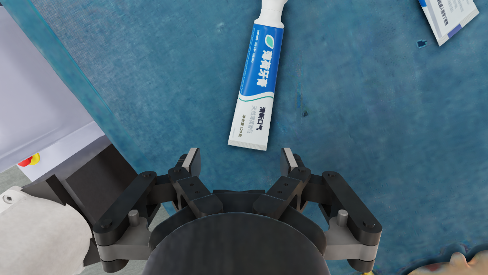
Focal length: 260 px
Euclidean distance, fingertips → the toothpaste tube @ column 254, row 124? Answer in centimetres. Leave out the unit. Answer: 14.9
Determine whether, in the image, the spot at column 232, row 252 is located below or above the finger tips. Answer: below
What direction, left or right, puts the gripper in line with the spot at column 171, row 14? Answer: left
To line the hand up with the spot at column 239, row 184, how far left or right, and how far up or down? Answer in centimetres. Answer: left 0.4, down 12.4
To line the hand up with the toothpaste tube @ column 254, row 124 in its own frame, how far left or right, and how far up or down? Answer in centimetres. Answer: right 1.8, down 1.8
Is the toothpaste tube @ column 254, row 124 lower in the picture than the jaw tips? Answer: no
